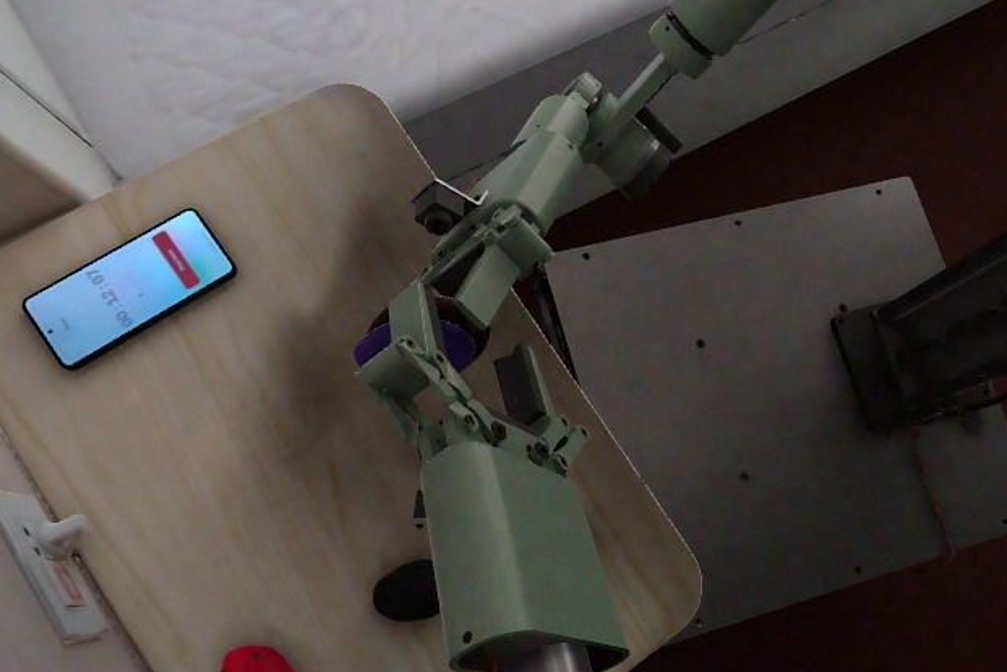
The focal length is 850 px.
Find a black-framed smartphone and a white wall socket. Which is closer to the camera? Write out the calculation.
Black-framed smartphone: pixel (174, 271), depth ~ 73.7 cm
White wall socket: pixel (70, 593), depth ~ 61.3 cm
Comparison: 61.3 < 73.7
Answer: white wall socket
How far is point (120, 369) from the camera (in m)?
0.72
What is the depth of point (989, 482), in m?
1.17
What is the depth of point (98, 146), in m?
0.88
